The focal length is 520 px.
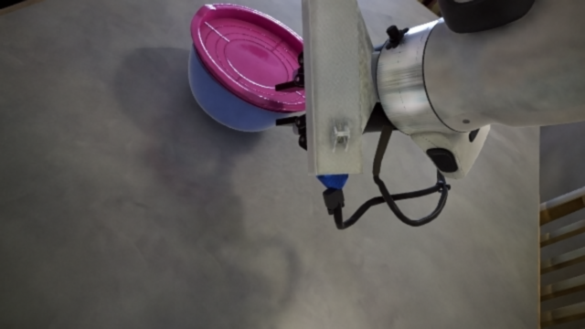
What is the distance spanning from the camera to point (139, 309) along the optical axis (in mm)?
432

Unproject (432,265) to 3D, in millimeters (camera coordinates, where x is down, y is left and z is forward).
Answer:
(127, -177, 655)

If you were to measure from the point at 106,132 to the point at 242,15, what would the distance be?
0.232m

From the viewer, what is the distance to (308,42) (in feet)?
1.248

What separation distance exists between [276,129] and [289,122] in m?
0.130

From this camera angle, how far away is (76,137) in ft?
1.678

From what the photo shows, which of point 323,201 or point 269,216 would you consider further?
point 323,201

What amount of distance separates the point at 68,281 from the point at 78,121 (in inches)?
7.03

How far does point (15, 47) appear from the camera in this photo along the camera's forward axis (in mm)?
546

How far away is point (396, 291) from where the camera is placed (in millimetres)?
593

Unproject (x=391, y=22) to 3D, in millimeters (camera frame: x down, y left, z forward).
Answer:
(-302, -211, 1103)

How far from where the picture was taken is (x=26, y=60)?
0.543m

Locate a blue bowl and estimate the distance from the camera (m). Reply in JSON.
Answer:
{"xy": [256, 120], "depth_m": 0.585}

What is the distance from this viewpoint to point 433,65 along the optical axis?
0.361 metres

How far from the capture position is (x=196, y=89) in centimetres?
58.7

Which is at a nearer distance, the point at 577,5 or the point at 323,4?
the point at 577,5

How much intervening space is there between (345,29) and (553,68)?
0.145 m

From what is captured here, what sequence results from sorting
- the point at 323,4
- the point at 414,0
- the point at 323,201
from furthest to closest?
the point at 414,0 > the point at 323,201 > the point at 323,4
